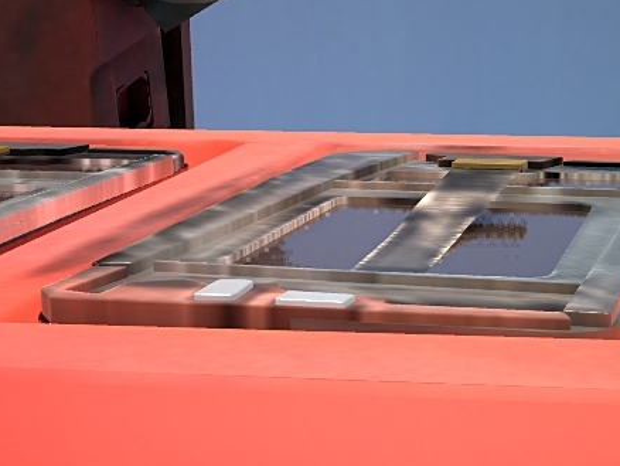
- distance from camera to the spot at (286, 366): 16.7 centimetres
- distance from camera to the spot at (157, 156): 33.1 centimetres
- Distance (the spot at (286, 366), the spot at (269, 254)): 6.7 centimetres
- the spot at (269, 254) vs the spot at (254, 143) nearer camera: the spot at (269, 254)
